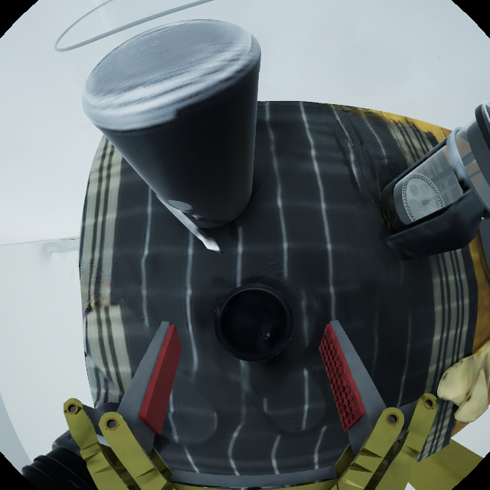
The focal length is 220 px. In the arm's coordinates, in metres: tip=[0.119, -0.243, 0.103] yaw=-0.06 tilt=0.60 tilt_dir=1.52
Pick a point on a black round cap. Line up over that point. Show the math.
Black round cap: pixel (251, 329)
Where the gripper would land: (249, 315)
Gap right in the picture ≈ 0.002 m
Gap up in the picture ≈ -0.011 m
Picture right, in the arm's axes = (cos(yaw), sin(yaw)) = (cos(-0.06), sin(-0.06)) = (0.998, -0.060)
Picture up, in the arm's axes = (-sin(yaw), cos(yaw)) = (0.060, 0.998)
Move = gap right · picture right + gap up · picture up = 0.002 · (0.998, -0.060) + (-0.011) · (0.060, 0.998) = (0.001, -0.011) m
Goal = tip + move = (0.119, -0.243) + (0.001, -0.011) = (0.120, -0.254) m
Length of the move = √(0.001² + (-0.011)²) = 0.011 m
Lined up before moving (within 0.02 m)? 0.011 < 0.02, so yes
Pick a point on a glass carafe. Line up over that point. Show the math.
Glass carafe: pixel (429, 190)
Where the gripper would land: (249, 315)
Gap right in the picture ≈ 0.133 m
Gap up in the picture ≈ 0.086 m
Picture right, in the arm's axes = (cos(yaw), sin(yaw)) = (cos(-0.06), sin(-0.06)) = (0.998, -0.060)
Picture up, in the arm's axes = (-sin(yaw), cos(yaw)) = (0.060, 0.998)
Move = gap right · picture right + gap up · picture up = 0.133 · (0.998, -0.060) + 0.086 · (0.060, 0.998) = (0.138, 0.078) m
Goal = tip + move = (0.119, -0.243) + (0.138, 0.078) = (0.257, -0.165) m
Length of the move = √(0.138² + 0.078²) = 0.159 m
Lined up before moving (within 0.02 m)? 0.159 ≥ 0.02, so no
